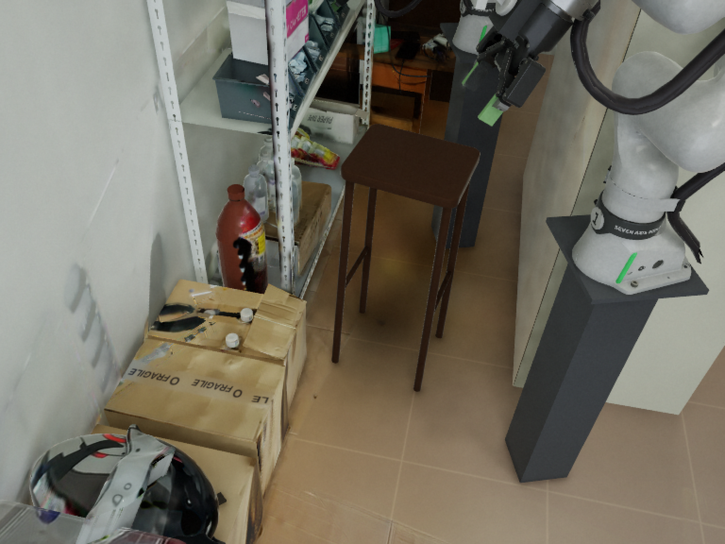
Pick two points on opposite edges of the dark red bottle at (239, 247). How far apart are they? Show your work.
True size: about 14.3 cm
Endpoints: (217, 249), (266, 245)
Size in the image = sqrt((266 - 217)^2 + (249 - 245)^2) = 49 px
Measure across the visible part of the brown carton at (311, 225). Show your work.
True size: about 30.7 cm
Endpoints: (305, 265), (319, 183)
Size in the image = sqrt((319 - 305)^2 + (265 - 183)^2) = 83 px
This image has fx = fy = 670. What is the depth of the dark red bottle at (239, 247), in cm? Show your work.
Distance = focal length * true size / size in the image = 670 * 14.3 / 49 = 195.5 cm
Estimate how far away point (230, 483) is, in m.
1.486
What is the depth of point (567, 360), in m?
1.460
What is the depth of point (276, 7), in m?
1.428
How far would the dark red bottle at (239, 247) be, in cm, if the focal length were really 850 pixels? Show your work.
Distance = focal length * true size / size in the image = 850 * 14.3 / 49 = 248.1 cm
